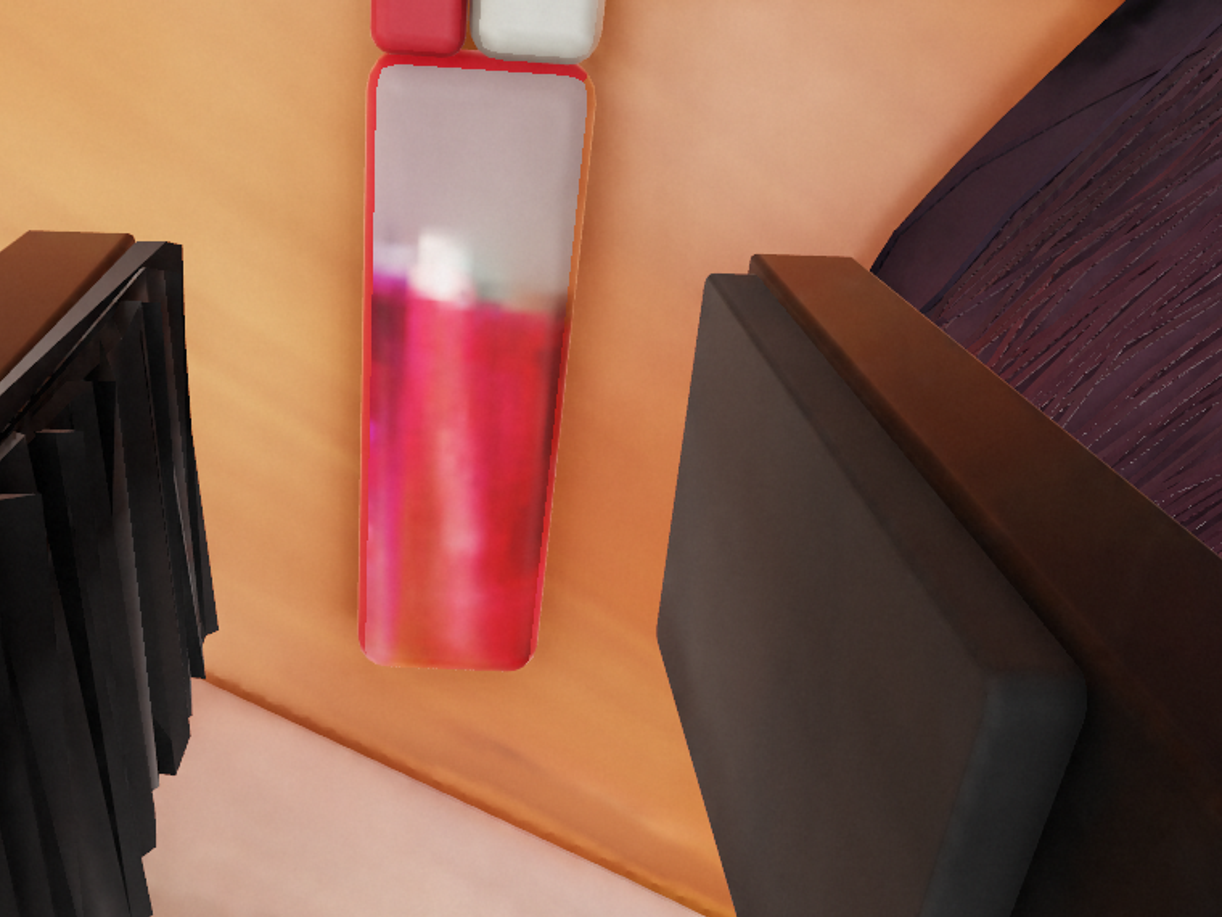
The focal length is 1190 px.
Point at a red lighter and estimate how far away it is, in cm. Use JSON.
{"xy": [497, 328], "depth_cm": 11.7}
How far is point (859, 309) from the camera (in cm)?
6.5
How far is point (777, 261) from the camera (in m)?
0.073
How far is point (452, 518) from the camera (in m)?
0.127
